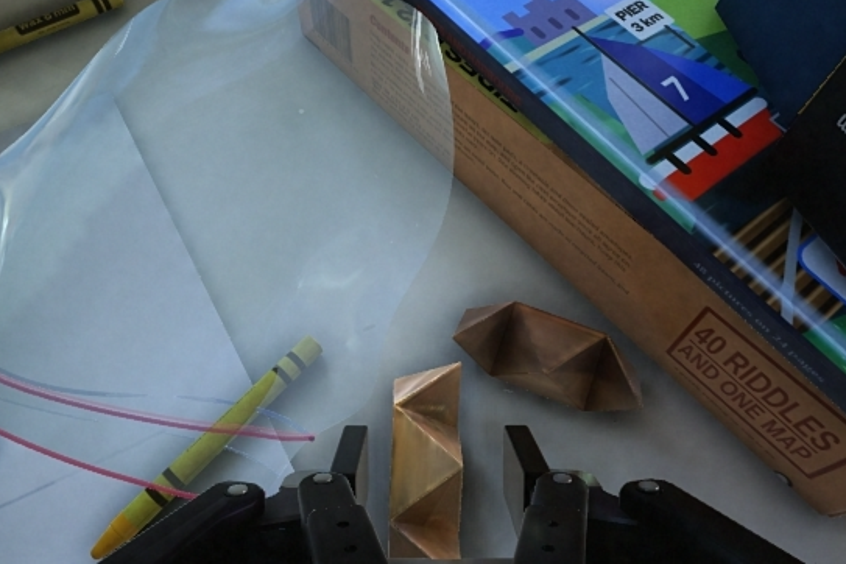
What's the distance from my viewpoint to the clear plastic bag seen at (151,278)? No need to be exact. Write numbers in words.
Seventeen centimetres

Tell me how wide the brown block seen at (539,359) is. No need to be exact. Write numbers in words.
Three centimetres

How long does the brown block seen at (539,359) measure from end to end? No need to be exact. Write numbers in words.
Six centimetres

